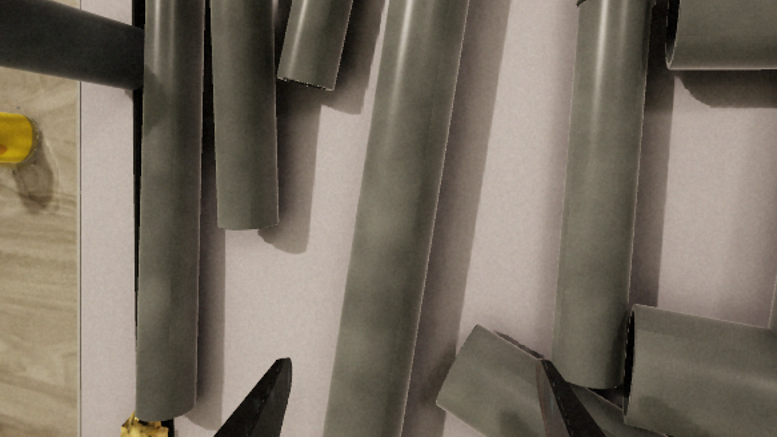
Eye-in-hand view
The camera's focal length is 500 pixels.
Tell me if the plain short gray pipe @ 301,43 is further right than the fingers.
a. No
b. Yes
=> a.
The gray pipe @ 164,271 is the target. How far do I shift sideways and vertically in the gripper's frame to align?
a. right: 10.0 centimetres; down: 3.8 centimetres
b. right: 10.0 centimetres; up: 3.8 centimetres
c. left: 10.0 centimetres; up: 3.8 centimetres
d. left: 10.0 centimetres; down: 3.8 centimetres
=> d.
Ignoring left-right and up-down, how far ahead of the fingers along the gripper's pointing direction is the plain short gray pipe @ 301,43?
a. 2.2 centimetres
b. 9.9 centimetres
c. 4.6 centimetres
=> b.
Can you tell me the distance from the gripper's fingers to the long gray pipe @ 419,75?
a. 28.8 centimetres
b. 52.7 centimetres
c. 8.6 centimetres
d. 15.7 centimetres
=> c.
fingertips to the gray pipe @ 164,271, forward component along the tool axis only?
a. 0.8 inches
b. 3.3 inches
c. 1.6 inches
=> b.
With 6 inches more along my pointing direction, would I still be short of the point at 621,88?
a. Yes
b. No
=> b.
